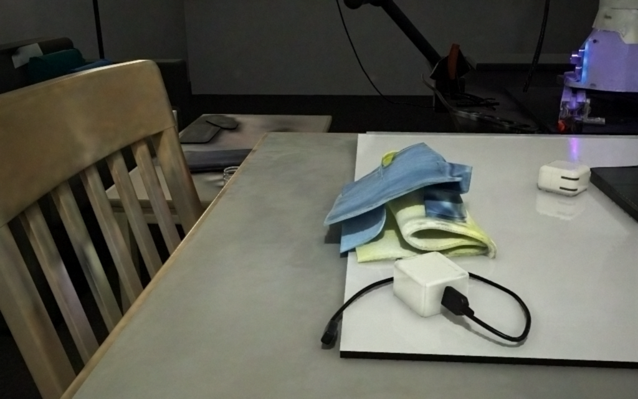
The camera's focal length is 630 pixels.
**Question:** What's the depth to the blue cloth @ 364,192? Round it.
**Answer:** Approx. 64 cm.

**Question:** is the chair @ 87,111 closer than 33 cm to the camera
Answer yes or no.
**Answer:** No.

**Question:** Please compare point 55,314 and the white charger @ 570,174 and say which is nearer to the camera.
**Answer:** The white charger @ 570,174.

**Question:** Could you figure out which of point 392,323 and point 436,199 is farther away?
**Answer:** Point 436,199.

